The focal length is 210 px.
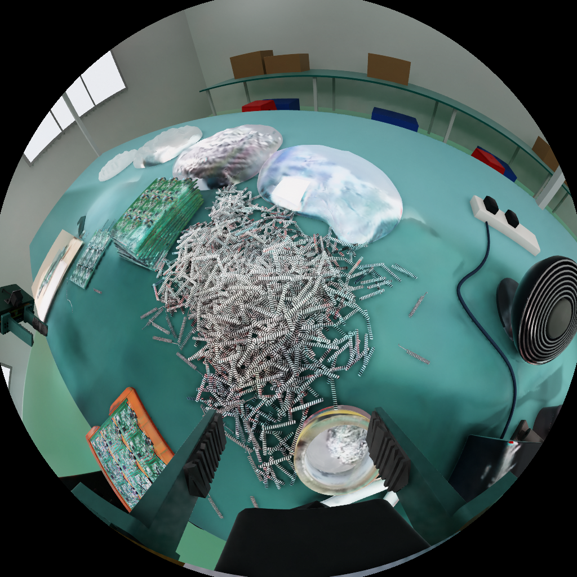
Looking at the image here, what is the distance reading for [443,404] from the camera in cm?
18.9

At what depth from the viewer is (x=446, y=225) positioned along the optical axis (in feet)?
1.02

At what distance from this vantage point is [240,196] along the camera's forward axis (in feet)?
1.22

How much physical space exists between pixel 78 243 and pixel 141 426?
0.65 meters

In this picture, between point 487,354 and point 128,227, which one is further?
point 128,227

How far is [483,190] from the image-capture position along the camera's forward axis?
36.2 centimetres

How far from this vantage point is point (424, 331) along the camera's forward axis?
0.778 ft

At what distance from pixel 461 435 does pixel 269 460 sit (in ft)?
0.88

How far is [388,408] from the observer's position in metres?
0.20

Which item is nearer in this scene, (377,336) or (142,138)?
(377,336)

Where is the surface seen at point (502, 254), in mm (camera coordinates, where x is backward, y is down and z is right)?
(-270, -74, 472)

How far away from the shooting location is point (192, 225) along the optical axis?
0.37m

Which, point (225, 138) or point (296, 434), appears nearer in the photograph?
point (296, 434)

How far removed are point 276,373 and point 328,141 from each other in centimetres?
58.7

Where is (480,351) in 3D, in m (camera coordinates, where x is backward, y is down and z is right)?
(-0.207, 0.098, 0.296)

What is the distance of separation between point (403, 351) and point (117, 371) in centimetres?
45.2

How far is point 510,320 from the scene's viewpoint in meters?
0.20
